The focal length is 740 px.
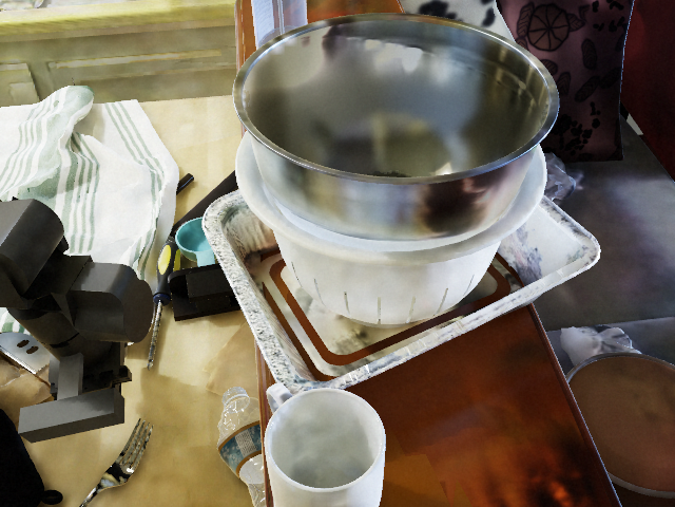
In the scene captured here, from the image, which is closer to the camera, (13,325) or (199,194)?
(13,325)

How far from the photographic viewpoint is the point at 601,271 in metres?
1.623

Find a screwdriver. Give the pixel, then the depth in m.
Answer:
(166,261), 0.963 m

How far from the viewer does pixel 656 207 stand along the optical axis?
1769 mm

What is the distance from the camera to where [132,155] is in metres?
1.173

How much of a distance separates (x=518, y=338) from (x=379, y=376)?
0.139 meters

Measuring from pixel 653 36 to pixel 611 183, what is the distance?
60.3 cm

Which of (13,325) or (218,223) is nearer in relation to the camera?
(218,223)

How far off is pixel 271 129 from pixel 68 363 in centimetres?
29.4

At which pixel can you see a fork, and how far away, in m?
(124, 473), 0.773 m

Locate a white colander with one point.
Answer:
(312, 260)

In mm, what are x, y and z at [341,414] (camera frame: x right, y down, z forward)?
(3, 119, 552)

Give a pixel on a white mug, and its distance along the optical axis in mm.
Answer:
[307, 433], 566 mm

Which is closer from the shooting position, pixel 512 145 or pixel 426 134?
pixel 512 145

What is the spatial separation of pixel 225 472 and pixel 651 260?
47.61 inches

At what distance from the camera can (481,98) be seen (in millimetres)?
686

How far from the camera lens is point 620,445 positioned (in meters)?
1.130

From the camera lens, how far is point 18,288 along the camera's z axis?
2.047 feet

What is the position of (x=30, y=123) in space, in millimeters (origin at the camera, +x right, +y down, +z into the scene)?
(-498, -211, 1204)

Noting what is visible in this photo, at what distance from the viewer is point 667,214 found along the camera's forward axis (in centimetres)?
174.9

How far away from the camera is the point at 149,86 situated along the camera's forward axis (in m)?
1.723

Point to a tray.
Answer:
[538,256]
